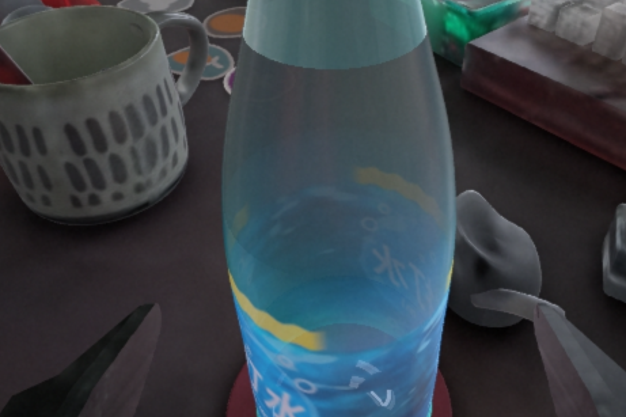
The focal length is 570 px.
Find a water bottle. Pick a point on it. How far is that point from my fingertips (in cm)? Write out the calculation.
Where the fingertips would meet: pixel (346, 293), depth ~ 13.9 cm
Water bottle: pixel (336, 140), depth ~ 11.7 cm
Forward = object depth - fingertip depth = 11.7 - 13.9 = -2.2 cm
Right of the fingertips ~ -0.2 cm
Down from the fingertips ~ -3.7 cm
Distance = sqrt(forward**2 + right**2 + down**2) = sqrt((-2.2)**2 + (-0.2)**2 + (-3.7)**2) = 4.3 cm
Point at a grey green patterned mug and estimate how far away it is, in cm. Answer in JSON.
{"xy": [72, 155], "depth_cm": 28.2}
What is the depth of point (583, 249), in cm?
30.4
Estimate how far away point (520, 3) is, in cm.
44.1
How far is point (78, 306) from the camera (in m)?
0.275
